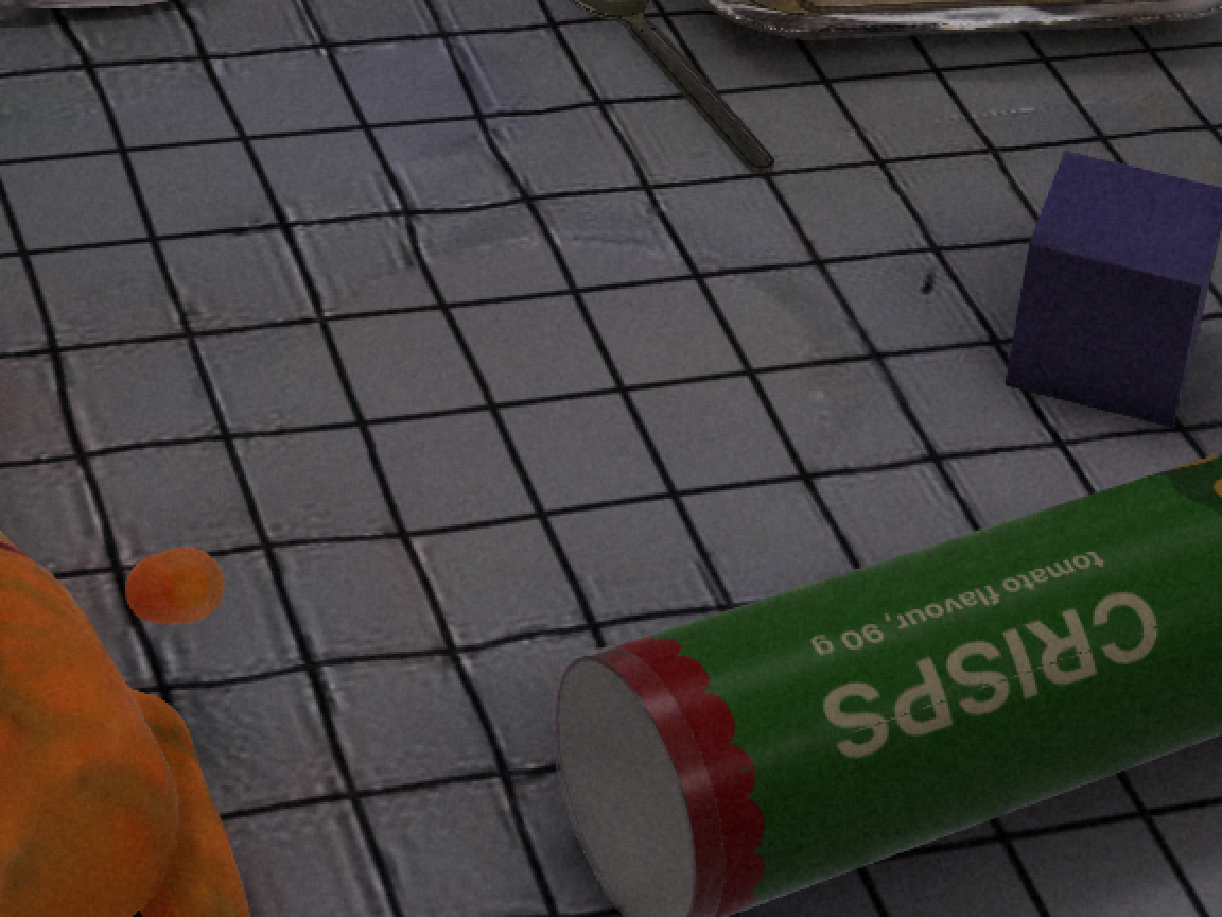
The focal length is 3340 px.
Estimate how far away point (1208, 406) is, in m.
0.984
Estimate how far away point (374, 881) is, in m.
0.803
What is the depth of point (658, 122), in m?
1.070
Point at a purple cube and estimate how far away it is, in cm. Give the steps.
Location: (1116, 330)
Edge pixels: (1086, 405), (1143, 168)
Size in pixels = sqrt((1143 - 1086)^2 + (405 - 168)^2) = 244 px
True size: about 7.2 cm
Distance from the camera = focal length * true size / size in pixels = 3340 * 7.2 / 244 = 98.6 cm
